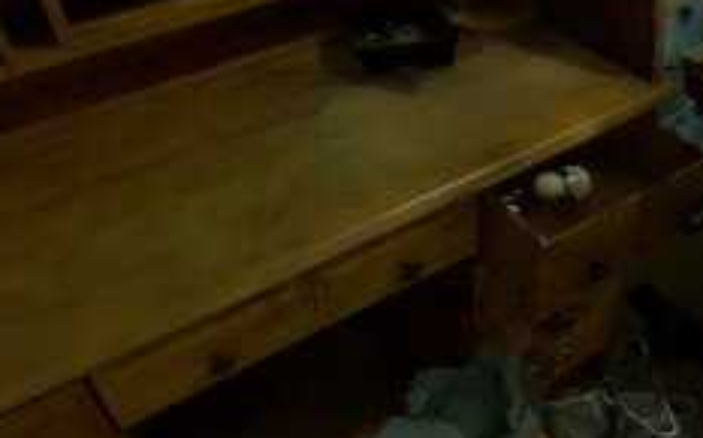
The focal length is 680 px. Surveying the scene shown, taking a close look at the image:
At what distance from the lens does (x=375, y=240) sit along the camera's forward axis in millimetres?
879

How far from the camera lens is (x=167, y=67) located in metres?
1.15

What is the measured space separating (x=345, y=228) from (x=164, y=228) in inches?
8.97

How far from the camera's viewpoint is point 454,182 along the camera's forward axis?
0.89 m

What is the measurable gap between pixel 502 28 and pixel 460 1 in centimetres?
9.2

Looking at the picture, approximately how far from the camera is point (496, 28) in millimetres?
1154

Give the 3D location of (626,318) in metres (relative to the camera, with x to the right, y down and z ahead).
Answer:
(0.688, 0.246, 1.648)

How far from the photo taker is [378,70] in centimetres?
109.1

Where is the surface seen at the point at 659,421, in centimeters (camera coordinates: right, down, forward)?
(58.3, 37.9, 124.4)

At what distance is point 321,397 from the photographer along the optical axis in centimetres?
158.9

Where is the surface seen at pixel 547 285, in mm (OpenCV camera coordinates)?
(263, 87, 888)

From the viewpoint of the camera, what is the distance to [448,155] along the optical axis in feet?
3.05

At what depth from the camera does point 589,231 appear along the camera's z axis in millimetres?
866

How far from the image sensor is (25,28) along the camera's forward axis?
3.190 feet
